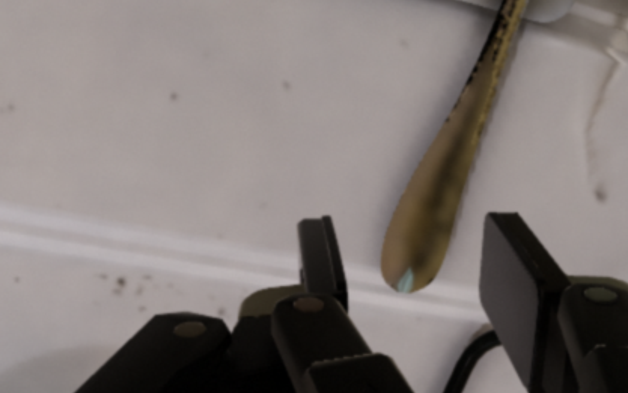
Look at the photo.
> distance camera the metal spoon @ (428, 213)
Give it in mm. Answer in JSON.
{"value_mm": 270}
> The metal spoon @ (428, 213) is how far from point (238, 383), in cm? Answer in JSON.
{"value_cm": 16.2}
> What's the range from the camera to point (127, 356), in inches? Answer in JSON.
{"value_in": 4.4}
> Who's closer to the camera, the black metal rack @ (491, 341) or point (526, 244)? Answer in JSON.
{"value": "point (526, 244)"}
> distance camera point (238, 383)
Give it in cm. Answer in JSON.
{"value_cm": 11.8}
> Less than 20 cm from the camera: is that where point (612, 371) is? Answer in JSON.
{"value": true}
